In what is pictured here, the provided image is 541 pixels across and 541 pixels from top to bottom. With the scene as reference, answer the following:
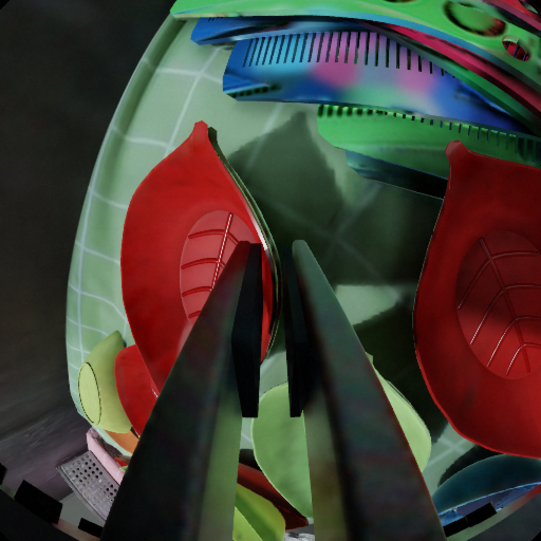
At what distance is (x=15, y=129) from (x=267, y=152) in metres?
0.13

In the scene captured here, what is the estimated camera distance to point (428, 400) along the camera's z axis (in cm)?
8.2

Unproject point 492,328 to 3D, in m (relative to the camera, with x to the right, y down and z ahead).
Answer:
(0.077, 0.020, 0.065)

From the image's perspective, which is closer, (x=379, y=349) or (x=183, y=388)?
(x=183, y=388)

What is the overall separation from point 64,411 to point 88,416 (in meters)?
0.25

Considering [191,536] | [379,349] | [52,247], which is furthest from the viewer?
[52,247]

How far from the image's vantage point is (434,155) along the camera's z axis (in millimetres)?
62

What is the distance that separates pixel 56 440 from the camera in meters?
0.32

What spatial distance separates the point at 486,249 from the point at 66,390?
453mm

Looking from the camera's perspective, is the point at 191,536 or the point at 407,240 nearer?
the point at 191,536

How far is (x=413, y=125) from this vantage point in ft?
0.20

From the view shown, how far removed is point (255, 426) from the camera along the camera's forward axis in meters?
0.10

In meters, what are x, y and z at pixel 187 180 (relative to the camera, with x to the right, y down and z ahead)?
(-0.028, -0.030, 0.080)

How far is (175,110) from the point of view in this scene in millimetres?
108

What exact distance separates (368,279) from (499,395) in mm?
71

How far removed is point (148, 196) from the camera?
0.276ft

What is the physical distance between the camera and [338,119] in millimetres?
73
